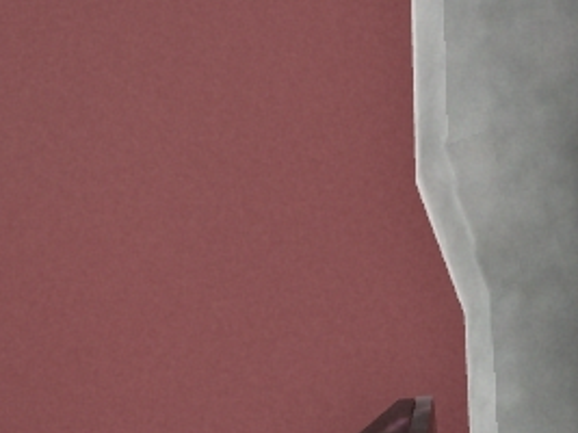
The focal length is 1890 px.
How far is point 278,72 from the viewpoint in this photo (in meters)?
0.173

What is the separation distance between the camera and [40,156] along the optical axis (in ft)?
0.570

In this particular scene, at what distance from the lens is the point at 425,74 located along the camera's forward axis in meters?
0.123

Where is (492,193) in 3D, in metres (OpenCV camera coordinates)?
(0.013, -0.001, 0.116)

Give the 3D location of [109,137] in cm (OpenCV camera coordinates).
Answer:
(-1.6, -0.7, 17.4)

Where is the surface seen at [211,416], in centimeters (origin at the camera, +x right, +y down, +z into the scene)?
(-0.7, 1.7, 16.4)

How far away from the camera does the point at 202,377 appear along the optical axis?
0.165 m

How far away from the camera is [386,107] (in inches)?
6.73

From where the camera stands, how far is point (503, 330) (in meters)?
0.116

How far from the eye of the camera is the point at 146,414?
165 mm

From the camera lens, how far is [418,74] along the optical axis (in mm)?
125

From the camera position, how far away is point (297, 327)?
16.6 centimetres
